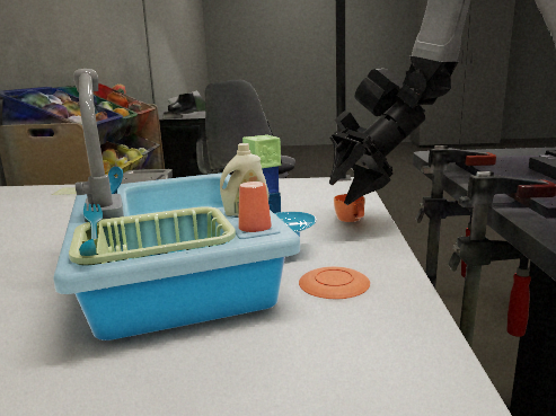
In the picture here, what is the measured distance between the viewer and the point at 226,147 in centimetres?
247.7

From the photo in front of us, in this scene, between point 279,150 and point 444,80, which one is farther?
point 279,150

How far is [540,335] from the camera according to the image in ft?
2.301

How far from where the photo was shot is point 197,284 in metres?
0.529

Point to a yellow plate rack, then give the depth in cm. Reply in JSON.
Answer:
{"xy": [226, 237], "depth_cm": 53.1}

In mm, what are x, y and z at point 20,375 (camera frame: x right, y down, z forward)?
(-257, 168, 469)

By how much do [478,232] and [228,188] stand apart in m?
0.324

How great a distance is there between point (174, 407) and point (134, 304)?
13.7 centimetres

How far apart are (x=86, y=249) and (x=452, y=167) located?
1.956 ft

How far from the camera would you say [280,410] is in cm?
40.5

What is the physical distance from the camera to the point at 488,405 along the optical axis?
1.316 feet

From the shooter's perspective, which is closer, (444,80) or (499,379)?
(444,80)

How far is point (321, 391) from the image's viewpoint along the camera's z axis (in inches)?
16.82

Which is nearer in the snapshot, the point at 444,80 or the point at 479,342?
the point at 444,80

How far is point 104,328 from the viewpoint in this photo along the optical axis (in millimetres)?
514

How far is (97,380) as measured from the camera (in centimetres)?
45.7

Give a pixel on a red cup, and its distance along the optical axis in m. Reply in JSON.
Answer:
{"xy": [255, 213], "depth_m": 0.551}

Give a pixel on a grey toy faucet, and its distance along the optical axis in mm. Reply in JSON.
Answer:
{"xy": [113, 206], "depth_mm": 638}

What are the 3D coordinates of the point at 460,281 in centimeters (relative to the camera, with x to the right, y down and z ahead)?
(81.7, 32.8, 208.3)

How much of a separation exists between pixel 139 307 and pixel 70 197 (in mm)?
734

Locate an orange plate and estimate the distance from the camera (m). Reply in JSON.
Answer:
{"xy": [326, 288], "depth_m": 0.611}
